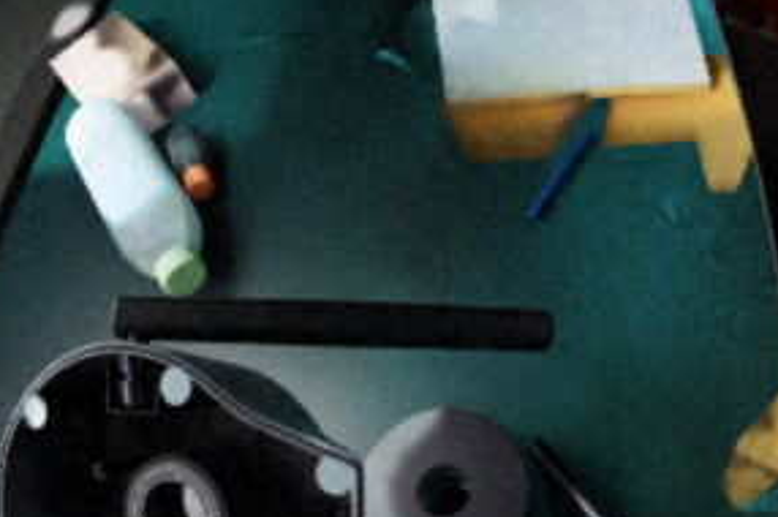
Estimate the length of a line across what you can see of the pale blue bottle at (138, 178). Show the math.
True size ≈ 7.6 cm
Opposite edges: (96, 203), (165, 164)
Apparent size = √((165 - 96)² + (203 - 164)²) = 79 px
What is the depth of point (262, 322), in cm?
23.3
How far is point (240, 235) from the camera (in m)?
0.70
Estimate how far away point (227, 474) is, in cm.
26.6
